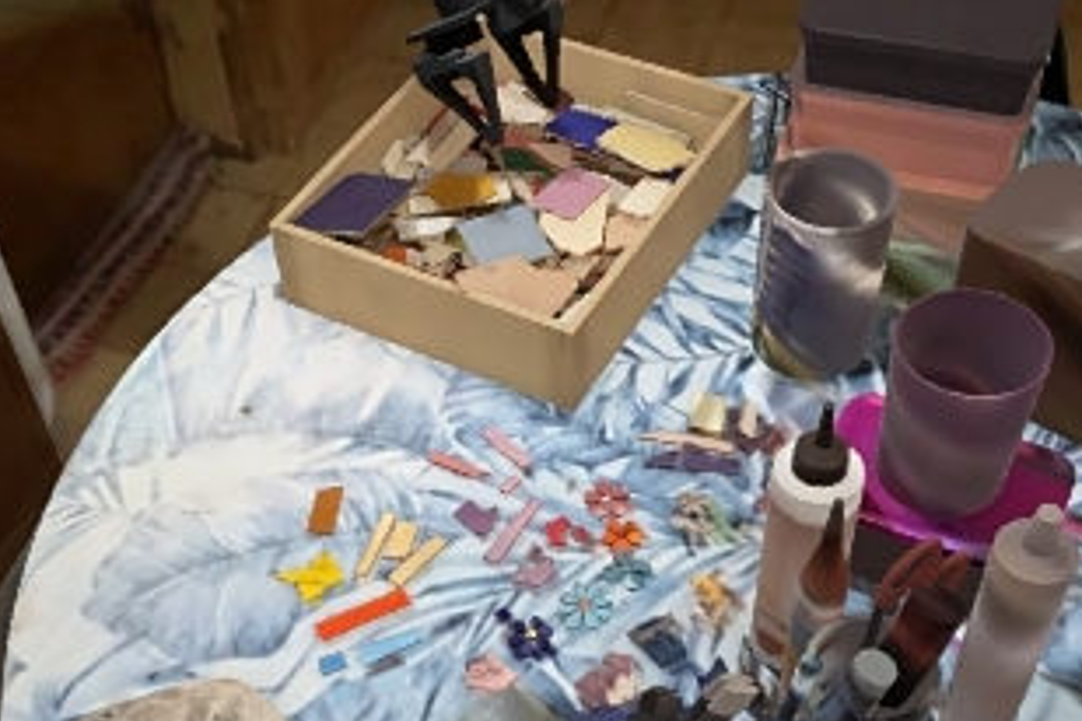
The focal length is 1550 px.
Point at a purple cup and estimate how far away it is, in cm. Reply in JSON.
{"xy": [957, 411], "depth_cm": 97.6}
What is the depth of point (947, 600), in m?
0.928
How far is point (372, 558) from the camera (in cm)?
117.1
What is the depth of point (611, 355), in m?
1.277
